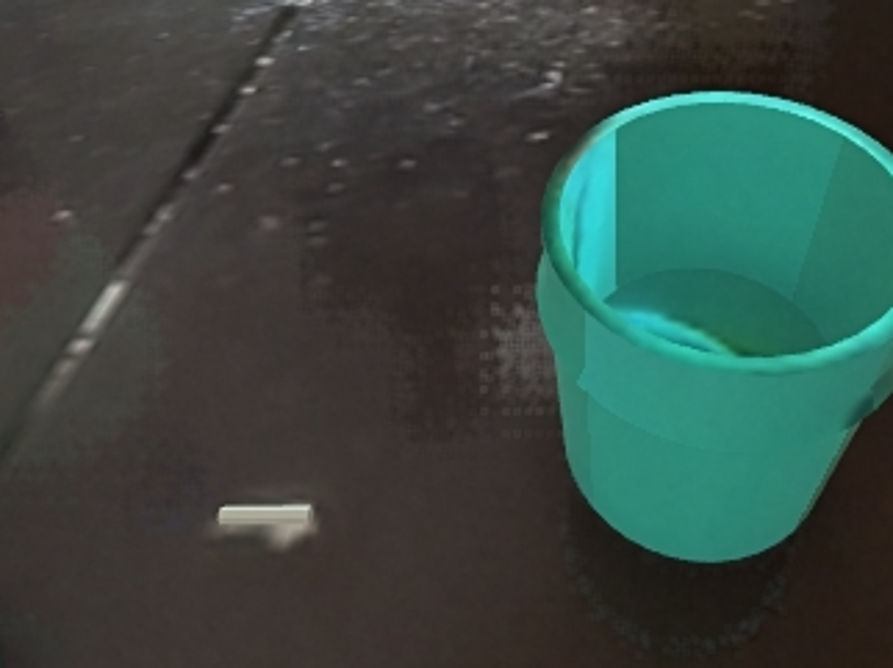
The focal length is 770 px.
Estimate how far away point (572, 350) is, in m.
0.068
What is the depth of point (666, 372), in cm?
5.9
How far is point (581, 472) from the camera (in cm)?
8.8
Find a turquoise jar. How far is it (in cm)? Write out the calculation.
Location: (733, 303)
Edge pixels: (640, 544), (783, 100)
Span in pixels = sqrt((783 - 640)^2 + (544 - 100)^2) = 466 px
Real span ≈ 5.0 cm
Depth = focal length * real span / span in pixels = 770 * 5.0 / 466 = 8.3 cm
